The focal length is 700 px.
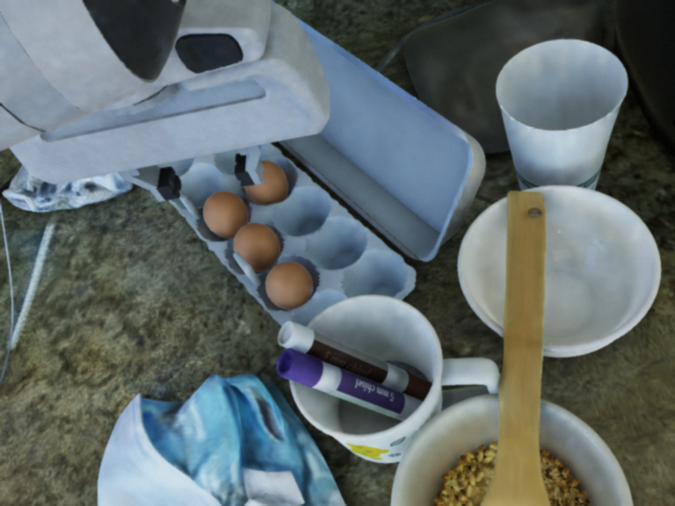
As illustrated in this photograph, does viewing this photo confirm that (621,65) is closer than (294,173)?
Yes

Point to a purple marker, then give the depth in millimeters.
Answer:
(398,402), 459 millimeters

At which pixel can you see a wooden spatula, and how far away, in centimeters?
(518,485), 38.6 centimeters

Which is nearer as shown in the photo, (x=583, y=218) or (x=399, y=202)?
(x=583, y=218)

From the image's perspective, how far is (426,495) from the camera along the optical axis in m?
0.433

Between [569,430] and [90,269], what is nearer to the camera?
[569,430]

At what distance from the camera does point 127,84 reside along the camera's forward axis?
259 mm

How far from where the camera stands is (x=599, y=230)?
49.3 cm

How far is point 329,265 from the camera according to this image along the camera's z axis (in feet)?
1.895

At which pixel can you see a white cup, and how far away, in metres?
(553, 128), 0.569 metres

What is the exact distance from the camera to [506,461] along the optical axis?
0.394m

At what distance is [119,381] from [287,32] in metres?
0.329

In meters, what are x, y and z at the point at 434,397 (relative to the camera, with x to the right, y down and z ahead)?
(0.057, 0.086, 0.413)

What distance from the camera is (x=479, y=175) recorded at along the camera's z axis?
1.615ft

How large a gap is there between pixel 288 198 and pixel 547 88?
226 millimetres

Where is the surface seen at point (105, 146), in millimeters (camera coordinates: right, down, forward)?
(-144, -66, 431)

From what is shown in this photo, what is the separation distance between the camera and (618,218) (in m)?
0.474

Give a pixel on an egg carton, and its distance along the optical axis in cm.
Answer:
(380, 150), 57.4 cm

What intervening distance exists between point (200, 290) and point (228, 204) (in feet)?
0.266

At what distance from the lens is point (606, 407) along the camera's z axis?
1.531ft

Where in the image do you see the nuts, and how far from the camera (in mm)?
(469,489), 432 mm

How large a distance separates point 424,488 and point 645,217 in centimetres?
27.1
